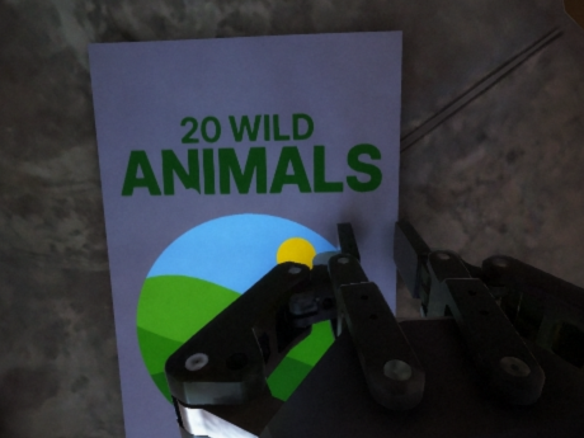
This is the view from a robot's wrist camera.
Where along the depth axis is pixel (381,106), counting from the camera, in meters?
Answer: 0.163 m.
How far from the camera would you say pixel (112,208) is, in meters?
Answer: 0.186 m.
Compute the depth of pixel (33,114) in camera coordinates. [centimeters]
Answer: 19.0 cm.
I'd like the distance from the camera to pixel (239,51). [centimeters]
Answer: 16.8 cm.
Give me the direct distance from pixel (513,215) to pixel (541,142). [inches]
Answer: 1.5 in.
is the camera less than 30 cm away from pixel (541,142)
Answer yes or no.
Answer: Yes.
